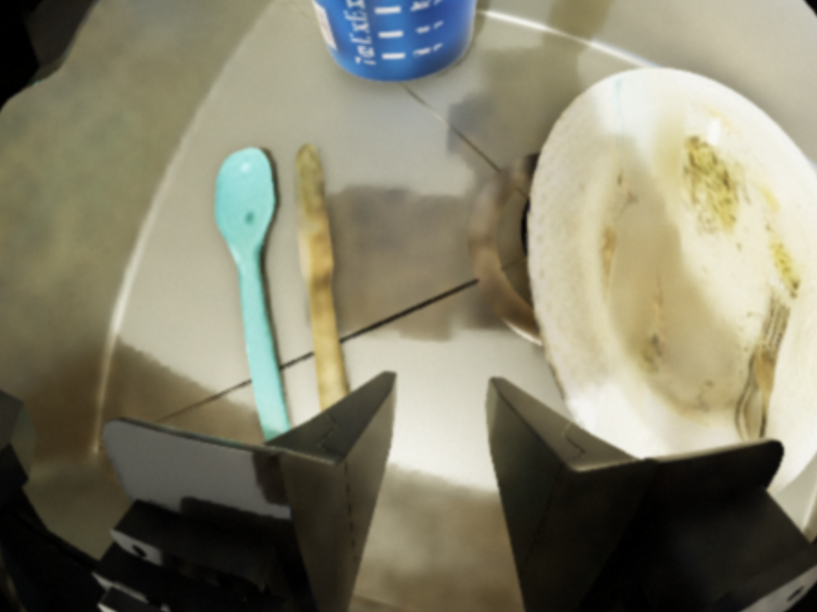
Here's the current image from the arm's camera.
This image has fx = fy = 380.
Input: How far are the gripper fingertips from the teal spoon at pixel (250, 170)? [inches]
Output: 6.8
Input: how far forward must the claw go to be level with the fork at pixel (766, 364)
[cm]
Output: 5.3
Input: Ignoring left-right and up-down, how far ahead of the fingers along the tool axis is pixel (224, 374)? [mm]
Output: 67
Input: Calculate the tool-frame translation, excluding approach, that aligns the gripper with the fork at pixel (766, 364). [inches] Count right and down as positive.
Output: [8.1, 1.1]
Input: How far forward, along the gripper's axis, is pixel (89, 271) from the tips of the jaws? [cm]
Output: 6.0
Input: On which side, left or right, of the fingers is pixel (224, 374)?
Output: left
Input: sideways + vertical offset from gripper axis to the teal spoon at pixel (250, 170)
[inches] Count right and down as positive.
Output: [-4.3, -2.9]
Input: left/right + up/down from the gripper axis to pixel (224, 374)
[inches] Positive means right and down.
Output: [-4.5, 1.4]
